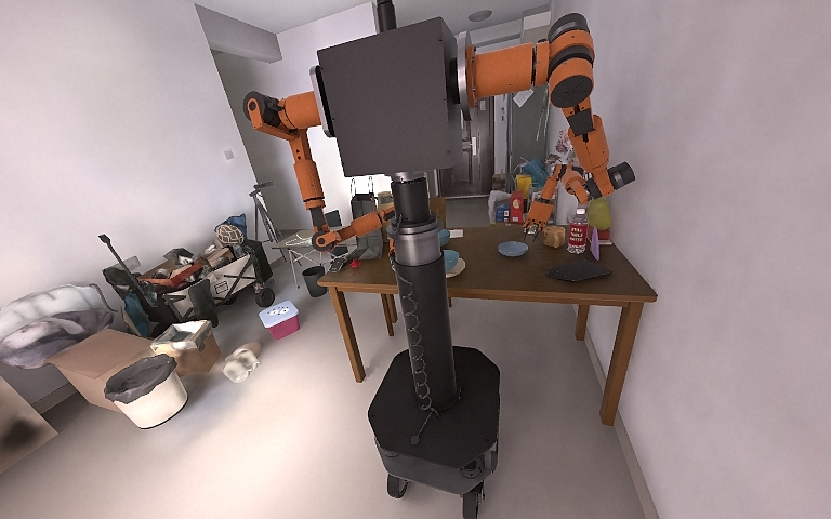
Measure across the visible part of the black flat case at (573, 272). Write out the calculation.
True size ≈ 21.4 cm
Edge pixels: (551, 277), (602, 266)
Apparent size = sqrt((602 - 551)^2 + (277 - 266)^2) = 52 px
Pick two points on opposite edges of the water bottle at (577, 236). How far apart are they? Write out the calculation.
True size ≈ 17.4 cm
Edge pixels: (575, 252), (580, 214)
Apparent size = sqrt((580 - 575)^2 + (252 - 214)^2) = 38 px
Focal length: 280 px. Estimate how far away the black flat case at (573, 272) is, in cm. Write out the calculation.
Distance from the camera = focal length * true size / apparent size = 280 * 21.4 / 52 = 115.2 cm
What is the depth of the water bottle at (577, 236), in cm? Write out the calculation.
Distance from the camera = focal length * true size / apparent size = 280 * 17.4 / 38 = 128.2 cm
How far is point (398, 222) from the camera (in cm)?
76.2
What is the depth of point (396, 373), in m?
1.183
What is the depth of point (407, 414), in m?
1.002
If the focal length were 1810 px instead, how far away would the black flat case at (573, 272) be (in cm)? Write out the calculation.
Distance from the camera = focal length * true size / apparent size = 1810 * 21.4 / 52 = 744.9 cm
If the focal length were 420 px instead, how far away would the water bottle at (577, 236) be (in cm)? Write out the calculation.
Distance from the camera = focal length * true size / apparent size = 420 * 17.4 / 38 = 192.3 cm
